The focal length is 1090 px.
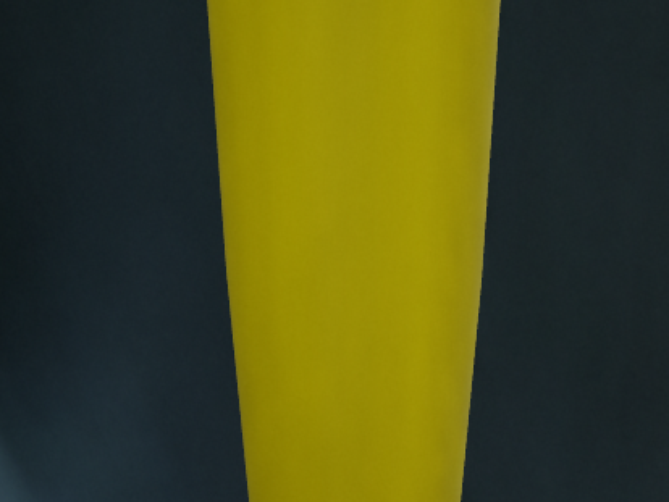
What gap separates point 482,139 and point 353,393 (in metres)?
0.018

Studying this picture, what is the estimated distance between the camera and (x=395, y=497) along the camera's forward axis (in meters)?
0.076

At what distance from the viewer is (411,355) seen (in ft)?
0.232

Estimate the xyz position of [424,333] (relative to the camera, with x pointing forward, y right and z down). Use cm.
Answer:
(7.1, 0.6, 0.5)

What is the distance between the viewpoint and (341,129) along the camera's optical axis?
0.209 ft

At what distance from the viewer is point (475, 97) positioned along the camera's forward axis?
67mm

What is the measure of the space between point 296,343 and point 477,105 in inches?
0.75

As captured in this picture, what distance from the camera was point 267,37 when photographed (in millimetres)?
63

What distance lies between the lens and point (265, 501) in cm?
7.9

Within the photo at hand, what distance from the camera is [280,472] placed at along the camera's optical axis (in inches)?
3.01

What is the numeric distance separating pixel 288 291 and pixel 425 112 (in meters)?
0.014

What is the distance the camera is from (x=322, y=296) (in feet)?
0.224

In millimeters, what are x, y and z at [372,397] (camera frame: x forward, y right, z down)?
(72, 2, 10)

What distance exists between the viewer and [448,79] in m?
0.064

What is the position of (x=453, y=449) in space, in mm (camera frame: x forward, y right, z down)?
(78, 9, 14)
